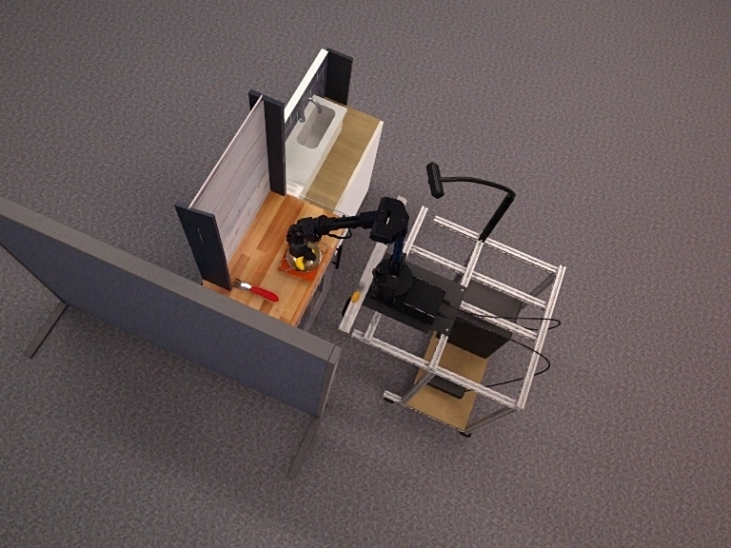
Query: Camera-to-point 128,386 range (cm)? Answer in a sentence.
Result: The scene depth at point 128,386 is 202 cm.
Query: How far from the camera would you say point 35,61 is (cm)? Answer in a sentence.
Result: The distance between the camera and point 35,61 comes out to 249 cm.
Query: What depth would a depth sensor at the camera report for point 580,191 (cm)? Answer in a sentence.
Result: In this image, the depth of point 580,191 is roughly 256 cm.
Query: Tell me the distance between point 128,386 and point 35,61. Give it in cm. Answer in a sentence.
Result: Point 35,61 lies at a distance from point 128,386 of about 153 cm.
